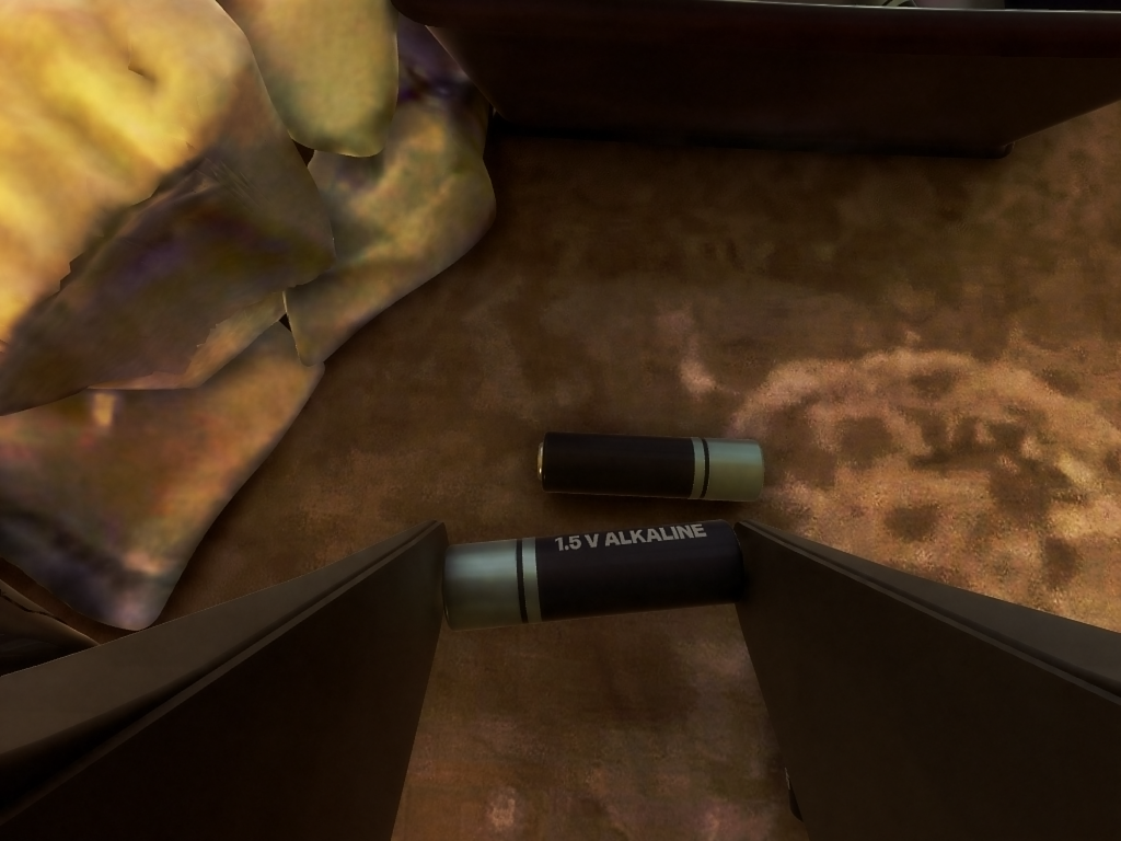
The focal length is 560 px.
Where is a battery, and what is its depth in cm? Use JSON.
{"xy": [470, 603], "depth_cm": 8.8}
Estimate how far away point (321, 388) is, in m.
0.140
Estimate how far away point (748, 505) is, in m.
0.134
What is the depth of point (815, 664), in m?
0.068
